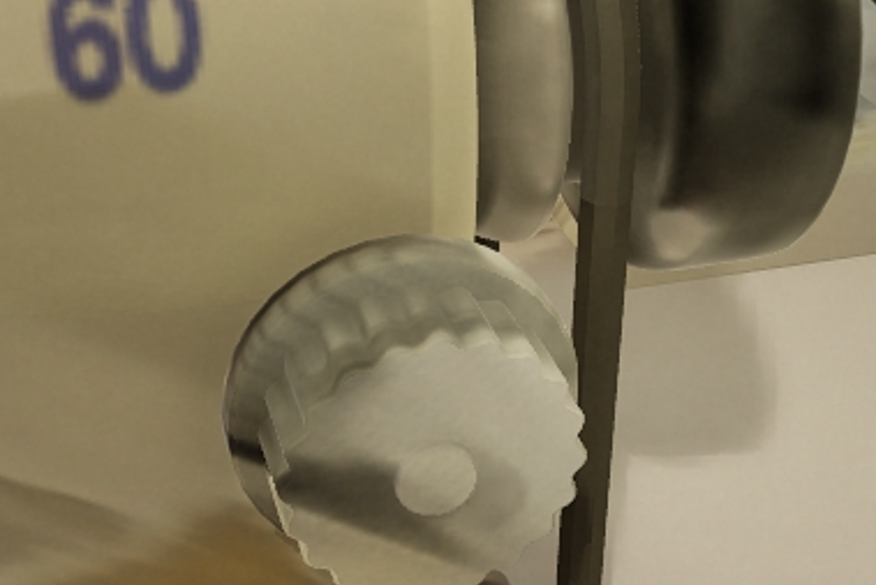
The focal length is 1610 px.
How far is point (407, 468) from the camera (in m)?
0.255
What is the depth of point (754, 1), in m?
0.267
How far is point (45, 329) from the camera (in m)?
0.271
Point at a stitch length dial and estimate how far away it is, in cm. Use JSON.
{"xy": [442, 442], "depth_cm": 25.5}
